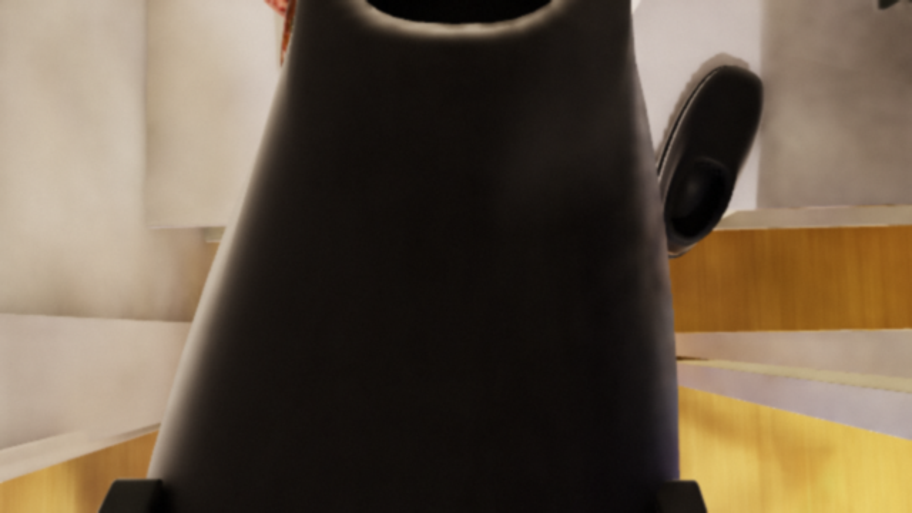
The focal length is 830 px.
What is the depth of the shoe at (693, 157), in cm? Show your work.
Physical size ≈ 9.2 cm
Endpoints: (664, 144), (740, 178)
Apparent size = √((740 − 664)² + (178 − 144)²) = 83 px
Distance from the camera = focal length × physical size / apparent size = 830 × 9.2 / 83 = 92.0 cm
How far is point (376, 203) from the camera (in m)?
0.132
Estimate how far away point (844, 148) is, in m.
0.946
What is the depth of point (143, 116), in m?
0.948
